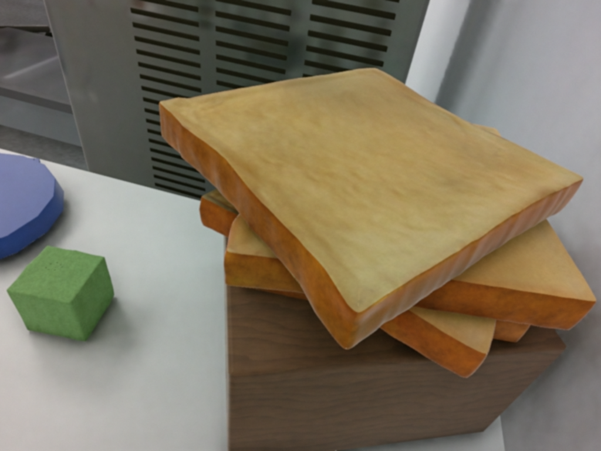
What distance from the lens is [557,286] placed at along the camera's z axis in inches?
4.73

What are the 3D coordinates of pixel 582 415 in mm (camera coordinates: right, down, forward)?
(109, 74, 153)

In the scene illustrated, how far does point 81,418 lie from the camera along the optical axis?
18.7 cm

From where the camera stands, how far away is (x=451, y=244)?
0.107 meters

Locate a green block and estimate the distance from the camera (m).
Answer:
(46,294), 0.196 m

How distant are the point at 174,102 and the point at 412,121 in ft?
0.317

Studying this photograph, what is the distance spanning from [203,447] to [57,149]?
183.1 centimetres

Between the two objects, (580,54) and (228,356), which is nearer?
(228,356)

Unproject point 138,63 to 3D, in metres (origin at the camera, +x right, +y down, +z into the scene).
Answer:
(-0.247, -0.247, 0.599)

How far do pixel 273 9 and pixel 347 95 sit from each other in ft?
1.294

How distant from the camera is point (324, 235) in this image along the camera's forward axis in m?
0.105

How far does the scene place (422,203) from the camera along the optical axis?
0.396 feet

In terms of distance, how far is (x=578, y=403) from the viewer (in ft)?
0.513

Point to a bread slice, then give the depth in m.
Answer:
(358,252), 0.102 m

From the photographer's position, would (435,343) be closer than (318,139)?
Yes

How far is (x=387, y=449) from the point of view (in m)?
0.193

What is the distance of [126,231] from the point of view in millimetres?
286

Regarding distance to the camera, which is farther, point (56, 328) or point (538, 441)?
point (56, 328)

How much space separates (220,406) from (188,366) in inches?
1.13
